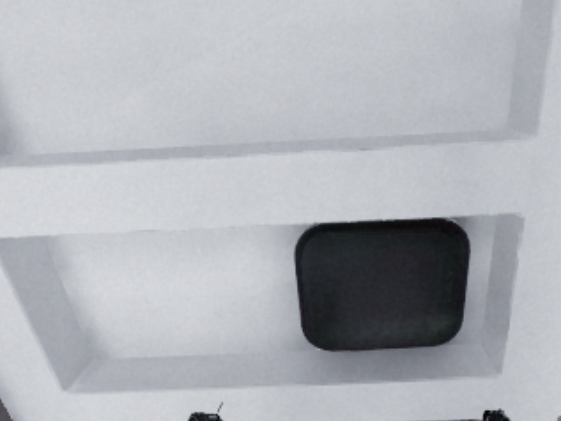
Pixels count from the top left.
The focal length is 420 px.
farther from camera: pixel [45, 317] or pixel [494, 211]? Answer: Pixel [45, 317]
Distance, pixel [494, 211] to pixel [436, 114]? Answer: 0.028 m
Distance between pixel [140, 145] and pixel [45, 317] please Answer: 0.052 m
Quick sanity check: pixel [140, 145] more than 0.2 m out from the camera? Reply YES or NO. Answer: NO
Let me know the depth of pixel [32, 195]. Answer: 0.103 m
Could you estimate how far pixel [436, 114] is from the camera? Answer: 0.101 m
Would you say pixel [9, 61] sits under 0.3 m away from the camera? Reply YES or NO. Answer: YES
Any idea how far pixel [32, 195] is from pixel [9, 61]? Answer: 0.031 m
